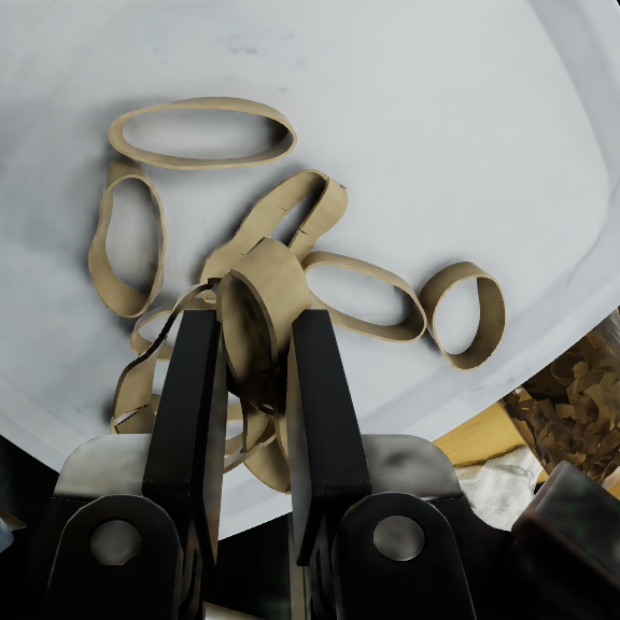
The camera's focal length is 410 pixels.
1. left or right for the spot at (506, 20)
right
2. Exercise: find the lateral displacement from the fingertips to the spot at (577, 47). Answer in metres.
right by 0.113
3. how far forward must the claw go to be level with the spot at (577, 47)
Answer in metres.
0.068
